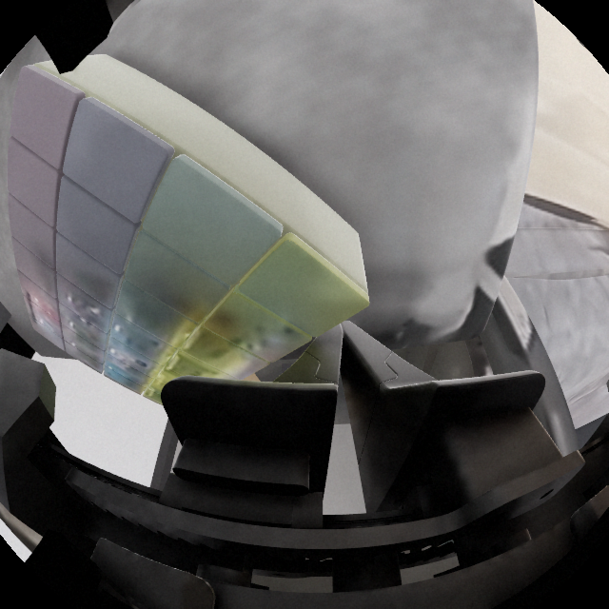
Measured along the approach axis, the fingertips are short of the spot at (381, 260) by 20 millimetres.
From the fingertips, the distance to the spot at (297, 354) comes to 70 millimetres.
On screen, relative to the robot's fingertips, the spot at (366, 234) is higher.
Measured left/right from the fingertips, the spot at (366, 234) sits 12 millimetres right.
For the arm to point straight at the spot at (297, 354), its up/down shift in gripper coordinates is 46 millimetres down.
